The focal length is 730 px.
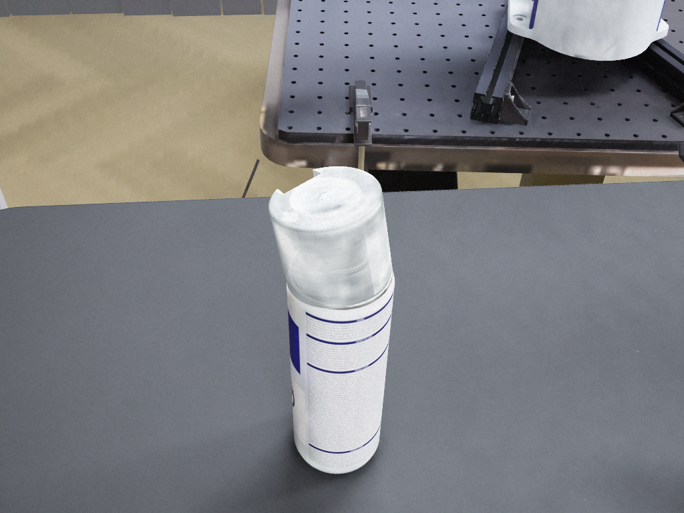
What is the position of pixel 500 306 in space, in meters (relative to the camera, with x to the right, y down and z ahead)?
(0.132, 0.042, 0.607)

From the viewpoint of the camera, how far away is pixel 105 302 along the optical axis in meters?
0.602

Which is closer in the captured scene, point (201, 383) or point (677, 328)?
point (201, 383)

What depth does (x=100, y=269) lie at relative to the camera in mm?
629

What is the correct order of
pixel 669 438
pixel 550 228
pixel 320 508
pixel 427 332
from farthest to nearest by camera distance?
pixel 550 228 → pixel 427 332 → pixel 669 438 → pixel 320 508

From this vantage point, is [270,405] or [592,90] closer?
[270,405]

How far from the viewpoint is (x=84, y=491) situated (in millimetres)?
481

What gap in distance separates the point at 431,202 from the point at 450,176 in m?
0.620

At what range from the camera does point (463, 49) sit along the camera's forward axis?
2.895 feet

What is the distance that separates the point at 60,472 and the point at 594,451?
1.205 feet

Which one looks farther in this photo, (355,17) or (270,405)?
(355,17)

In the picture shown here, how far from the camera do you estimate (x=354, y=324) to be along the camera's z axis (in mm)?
385

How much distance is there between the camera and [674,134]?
30.00 inches

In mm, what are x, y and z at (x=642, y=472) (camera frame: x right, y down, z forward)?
(206, 148, 498)

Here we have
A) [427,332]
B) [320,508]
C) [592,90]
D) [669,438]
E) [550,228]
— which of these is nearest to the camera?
[320,508]

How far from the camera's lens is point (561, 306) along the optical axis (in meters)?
0.608

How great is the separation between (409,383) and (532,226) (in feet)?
0.724

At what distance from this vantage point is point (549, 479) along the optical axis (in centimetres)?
49.3

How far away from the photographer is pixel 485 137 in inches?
29.50

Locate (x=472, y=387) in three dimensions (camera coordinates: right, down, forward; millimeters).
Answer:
(98, 98, 547)

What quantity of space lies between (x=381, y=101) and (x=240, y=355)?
35.6 centimetres

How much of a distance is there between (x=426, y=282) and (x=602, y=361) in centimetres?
15.5

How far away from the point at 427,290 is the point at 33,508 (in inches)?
13.27
